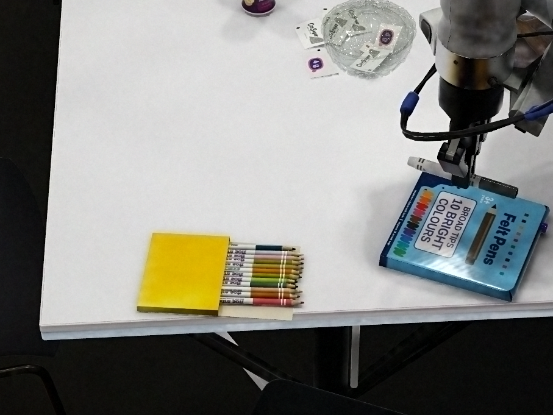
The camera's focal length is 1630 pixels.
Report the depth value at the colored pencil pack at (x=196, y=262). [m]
About 2.0 meters from the camera.
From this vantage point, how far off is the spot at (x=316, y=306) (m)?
About 1.9 meters.
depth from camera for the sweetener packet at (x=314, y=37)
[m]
Depth: 2.3 meters.
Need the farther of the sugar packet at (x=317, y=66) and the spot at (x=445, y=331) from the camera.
Farther: the spot at (x=445, y=331)
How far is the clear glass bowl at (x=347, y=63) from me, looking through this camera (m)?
Estimated at 2.2 meters.
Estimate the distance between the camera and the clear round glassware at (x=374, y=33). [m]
The depth is 2.2 meters.
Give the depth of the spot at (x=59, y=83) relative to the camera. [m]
Around 2.2 meters.
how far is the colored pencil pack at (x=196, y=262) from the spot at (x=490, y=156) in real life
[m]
Best guess: 0.4 meters.
